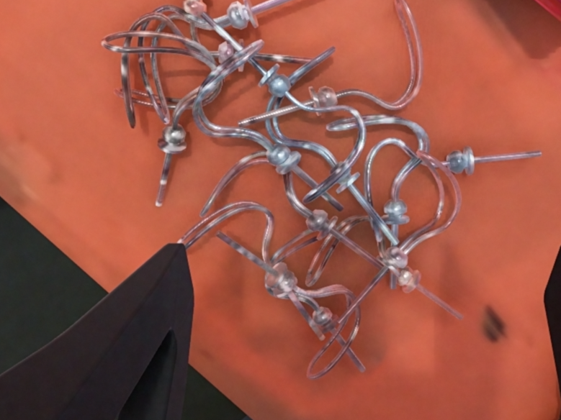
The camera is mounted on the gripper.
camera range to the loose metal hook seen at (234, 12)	17.1 centimeters
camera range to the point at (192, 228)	19.7 centimeters
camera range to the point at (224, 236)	18.3 centimeters
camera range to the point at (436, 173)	19.0 centimeters
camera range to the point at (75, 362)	6.7 centimeters
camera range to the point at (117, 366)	7.3 centimeters
